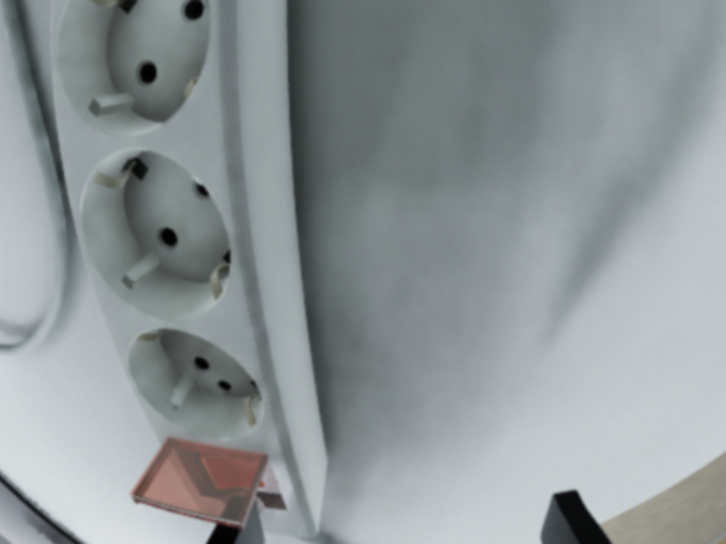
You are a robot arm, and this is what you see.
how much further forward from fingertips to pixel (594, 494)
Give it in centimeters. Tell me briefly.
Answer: Pixel (594, 494) is 6.6 centimeters ahead.
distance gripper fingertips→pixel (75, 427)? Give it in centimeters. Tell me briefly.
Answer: The fingertips are 20.2 centimeters from pixel (75, 427).
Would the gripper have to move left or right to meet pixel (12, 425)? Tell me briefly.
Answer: Left, I think.
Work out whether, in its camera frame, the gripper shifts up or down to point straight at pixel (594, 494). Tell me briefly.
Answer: Head down to aim at pixel (594, 494).
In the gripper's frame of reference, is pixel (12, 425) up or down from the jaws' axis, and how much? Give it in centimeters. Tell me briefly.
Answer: Move 6.7 centimeters down.
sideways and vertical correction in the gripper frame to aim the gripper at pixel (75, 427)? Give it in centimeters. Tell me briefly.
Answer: Move the gripper 19.0 centimeters left and 3.5 centimeters down.
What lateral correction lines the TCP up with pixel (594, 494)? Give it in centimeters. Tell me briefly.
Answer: About 11.4 centimeters right.
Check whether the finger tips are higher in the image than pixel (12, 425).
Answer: No.
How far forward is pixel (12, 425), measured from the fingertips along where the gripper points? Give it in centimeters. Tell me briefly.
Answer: Around 7.0 centimeters to go.
